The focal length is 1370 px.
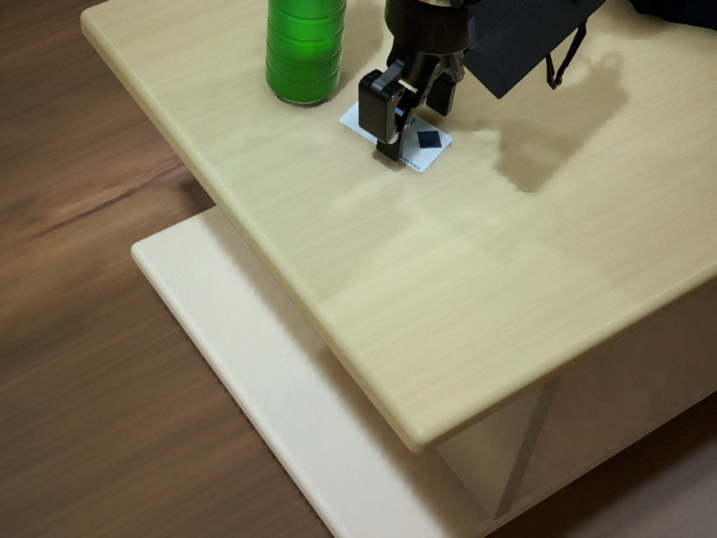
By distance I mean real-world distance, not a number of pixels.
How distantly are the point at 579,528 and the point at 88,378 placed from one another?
54.4 centimetres

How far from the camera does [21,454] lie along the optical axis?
141.3 cm

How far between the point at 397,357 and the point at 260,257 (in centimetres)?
14.4

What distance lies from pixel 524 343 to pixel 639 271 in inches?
4.75

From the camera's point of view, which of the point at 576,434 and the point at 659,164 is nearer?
the point at 659,164

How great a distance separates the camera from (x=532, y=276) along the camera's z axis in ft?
3.443

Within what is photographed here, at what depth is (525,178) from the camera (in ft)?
3.636

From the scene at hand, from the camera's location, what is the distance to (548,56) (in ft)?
3.548

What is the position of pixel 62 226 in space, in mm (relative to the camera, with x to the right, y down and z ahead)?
(-345, -49, 1595)

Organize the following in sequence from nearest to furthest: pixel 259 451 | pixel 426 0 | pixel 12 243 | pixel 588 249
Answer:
pixel 426 0
pixel 588 249
pixel 259 451
pixel 12 243

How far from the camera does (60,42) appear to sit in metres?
1.773

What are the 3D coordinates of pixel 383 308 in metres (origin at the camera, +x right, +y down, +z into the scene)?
(0.018, 0.029, 1.018)

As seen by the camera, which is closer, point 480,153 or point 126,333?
point 480,153

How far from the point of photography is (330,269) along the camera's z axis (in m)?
1.036

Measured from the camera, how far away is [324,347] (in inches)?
54.09

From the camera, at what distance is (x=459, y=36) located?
0.988 metres

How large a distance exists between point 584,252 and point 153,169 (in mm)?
735
